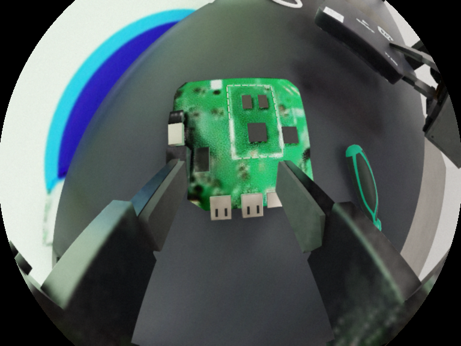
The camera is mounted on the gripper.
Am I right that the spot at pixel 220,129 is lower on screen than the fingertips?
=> no
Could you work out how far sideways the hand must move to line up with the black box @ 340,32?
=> right 104 mm
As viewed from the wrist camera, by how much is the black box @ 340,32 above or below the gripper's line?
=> up 119 mm
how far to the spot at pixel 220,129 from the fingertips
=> 45 mm
